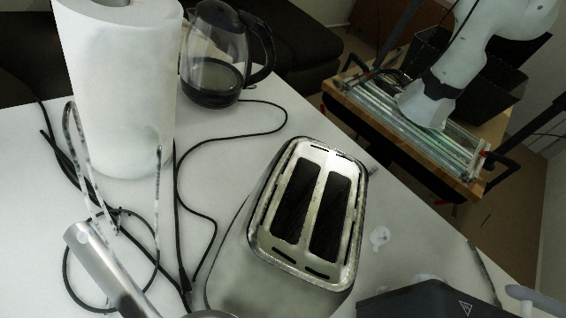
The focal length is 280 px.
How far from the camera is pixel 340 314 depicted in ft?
1.514

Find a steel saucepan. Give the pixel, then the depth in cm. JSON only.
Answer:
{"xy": [96, 262], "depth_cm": 30.2}

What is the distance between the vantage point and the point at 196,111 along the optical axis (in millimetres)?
664

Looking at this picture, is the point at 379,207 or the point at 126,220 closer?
the point at 126,220

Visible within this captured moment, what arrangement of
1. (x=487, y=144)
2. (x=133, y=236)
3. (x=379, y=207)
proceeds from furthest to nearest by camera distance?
(x=487, y=144), (x=379, y=207), (x=133, y=236)

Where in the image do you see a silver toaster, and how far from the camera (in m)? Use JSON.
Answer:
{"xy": [305, 185], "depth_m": 0.445}

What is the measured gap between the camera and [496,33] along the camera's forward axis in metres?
0.692

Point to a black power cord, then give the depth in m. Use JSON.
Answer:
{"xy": [184, 276], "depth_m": 0.406}

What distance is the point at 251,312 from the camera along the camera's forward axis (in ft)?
1.143

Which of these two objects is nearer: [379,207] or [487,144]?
[379,207]

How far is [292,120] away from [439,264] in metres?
0.481

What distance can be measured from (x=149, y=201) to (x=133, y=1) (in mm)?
305

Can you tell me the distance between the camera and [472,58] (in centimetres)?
72.1

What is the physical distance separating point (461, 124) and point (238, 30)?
0.951 meters

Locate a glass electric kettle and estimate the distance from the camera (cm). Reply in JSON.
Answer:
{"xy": [221, 63], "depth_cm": 58.6}

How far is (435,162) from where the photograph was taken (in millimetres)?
870

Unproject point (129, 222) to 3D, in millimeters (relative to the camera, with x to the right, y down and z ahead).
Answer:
(-246, 101, 448)

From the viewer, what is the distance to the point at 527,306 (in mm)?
337

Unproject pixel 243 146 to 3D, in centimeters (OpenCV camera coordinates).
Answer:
(-9.0, -2.9, 64.0)

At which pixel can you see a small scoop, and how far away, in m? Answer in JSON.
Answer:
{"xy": [379, 232], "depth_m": 0.590}

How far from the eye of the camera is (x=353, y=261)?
1.039ft

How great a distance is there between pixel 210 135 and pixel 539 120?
90.8 centimetres
